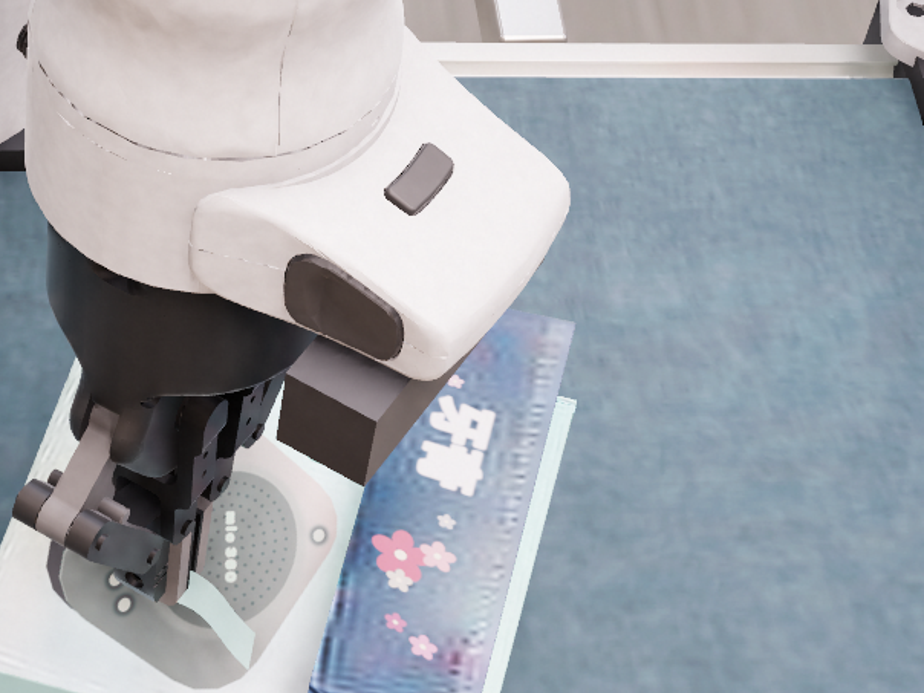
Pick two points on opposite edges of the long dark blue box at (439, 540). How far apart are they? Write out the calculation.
True size ≈ 4.9 cm
Opposite edges: (355, 519), (515, 560)
Size in the image = √((515 − 355)² + (560 − 519)²) = 165 px
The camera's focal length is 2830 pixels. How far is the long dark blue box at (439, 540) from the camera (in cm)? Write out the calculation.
Distance = focal length × true size / size in the image = 2830 × 4.9 / 165 = 84.0 cm
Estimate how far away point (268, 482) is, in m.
0.899
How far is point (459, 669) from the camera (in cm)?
82.0
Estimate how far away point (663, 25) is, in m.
2.238
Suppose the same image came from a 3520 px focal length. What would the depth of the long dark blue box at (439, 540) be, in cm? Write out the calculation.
Distance = focal length × true size / size in the image = 3520 × 4.9 / 165 = 104.5 cm
